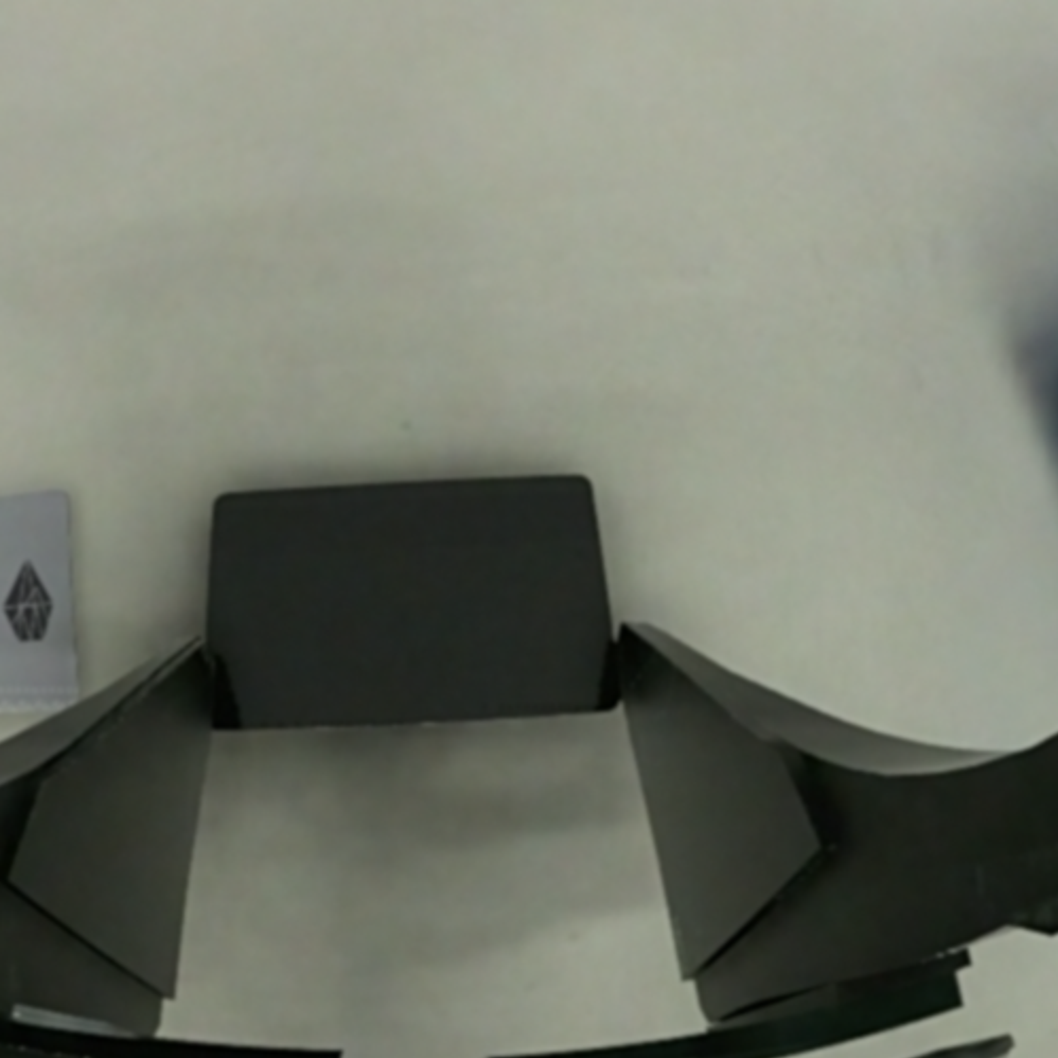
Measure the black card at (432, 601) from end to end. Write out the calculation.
Real span ≈ 8.6 cm
Edge pixels: (205, 614), (608, 592)
Span in the image = √((608 - 205)² + (614 - 592)²) = 404 px
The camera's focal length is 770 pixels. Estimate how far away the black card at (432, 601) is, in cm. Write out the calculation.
Depth = focal length · real span / span in the image = 770 · 8.6 / 404 = 16.4 cm
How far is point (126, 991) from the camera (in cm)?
10.2
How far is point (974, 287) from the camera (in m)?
0.19
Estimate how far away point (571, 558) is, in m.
0.16
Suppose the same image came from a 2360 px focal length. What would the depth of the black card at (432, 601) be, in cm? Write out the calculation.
Depth = focal length · real span / span in the image = 2360 · 8.6 / 404 = 50.2 cm
